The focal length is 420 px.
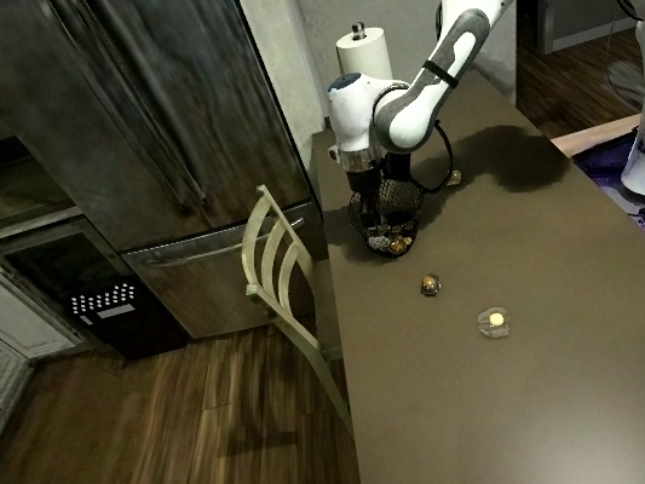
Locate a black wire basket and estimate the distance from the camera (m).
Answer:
(395, 213), 1.067 m

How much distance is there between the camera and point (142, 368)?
7.318ft

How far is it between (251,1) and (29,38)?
622 millimetres

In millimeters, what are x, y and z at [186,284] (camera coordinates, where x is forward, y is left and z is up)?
(1901, 591, -188)

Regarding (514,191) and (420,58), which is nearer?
(514,191)

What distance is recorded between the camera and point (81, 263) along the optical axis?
6.384 feet

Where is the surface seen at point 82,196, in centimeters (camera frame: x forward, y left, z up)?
(159.5, 86.7, 16.5)

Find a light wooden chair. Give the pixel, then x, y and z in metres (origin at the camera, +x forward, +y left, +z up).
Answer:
[280, 316], at (1.037, 0.101, -0.181)

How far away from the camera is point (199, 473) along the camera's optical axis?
1718 mm

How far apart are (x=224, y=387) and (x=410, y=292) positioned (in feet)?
4.573

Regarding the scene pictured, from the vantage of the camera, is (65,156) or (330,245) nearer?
(330,245)

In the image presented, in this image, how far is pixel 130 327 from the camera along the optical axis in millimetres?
2106

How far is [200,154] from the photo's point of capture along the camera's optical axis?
1.484m

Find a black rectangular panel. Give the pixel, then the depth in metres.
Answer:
[144,335], 2.155 metres

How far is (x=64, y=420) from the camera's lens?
2140 mm

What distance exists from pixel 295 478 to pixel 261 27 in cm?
156.1

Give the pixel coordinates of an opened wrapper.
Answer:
(485,328)

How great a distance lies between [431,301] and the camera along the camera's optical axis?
841 millimetres

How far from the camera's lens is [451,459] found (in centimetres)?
62.4

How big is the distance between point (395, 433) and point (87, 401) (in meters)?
2.036

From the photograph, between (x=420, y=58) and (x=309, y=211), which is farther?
(x=420, y=58)
